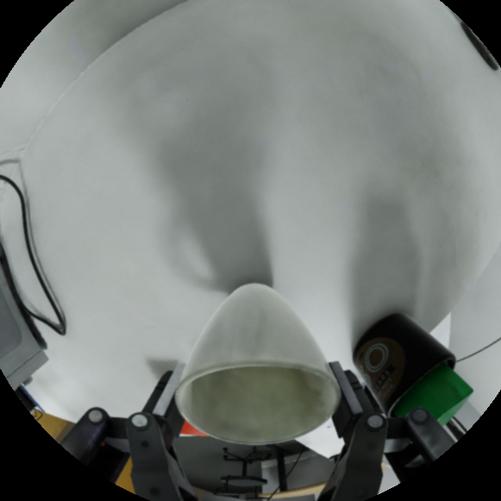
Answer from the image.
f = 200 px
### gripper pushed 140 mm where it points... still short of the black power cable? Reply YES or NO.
NO

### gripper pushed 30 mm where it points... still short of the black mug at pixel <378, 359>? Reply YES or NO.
YES

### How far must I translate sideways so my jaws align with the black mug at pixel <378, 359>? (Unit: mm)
Should be 116 mm right.

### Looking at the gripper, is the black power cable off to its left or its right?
Left, judging by the image.

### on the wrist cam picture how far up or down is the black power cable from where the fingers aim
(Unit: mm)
It's 94 mm down.

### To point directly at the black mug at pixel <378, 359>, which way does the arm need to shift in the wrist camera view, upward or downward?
The answer is down.

